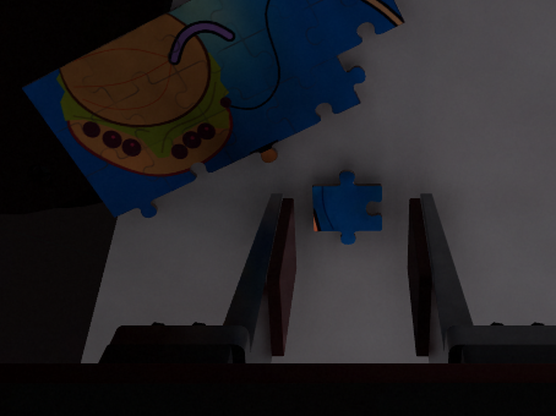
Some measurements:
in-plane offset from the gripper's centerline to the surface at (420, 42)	Right by 1.9 centimetres; up by 5.3 centimetres
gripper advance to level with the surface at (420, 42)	1.0 centimetres
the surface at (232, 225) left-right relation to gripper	Left
